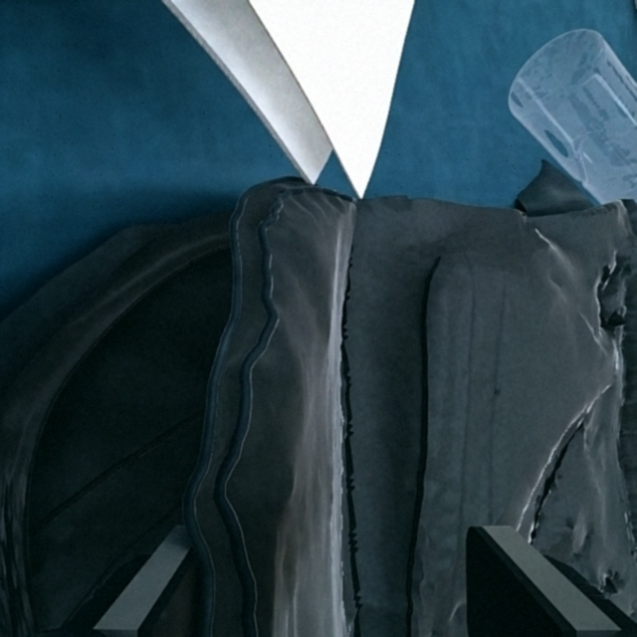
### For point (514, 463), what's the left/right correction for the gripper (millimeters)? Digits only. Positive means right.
76

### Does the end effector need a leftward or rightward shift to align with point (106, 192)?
left

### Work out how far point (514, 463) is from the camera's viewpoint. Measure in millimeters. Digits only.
225

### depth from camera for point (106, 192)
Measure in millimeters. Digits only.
194

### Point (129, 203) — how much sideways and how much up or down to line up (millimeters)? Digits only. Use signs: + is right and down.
[-72, -91]

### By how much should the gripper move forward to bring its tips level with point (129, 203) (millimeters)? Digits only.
102

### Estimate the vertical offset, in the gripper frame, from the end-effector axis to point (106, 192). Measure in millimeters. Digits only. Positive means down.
-94

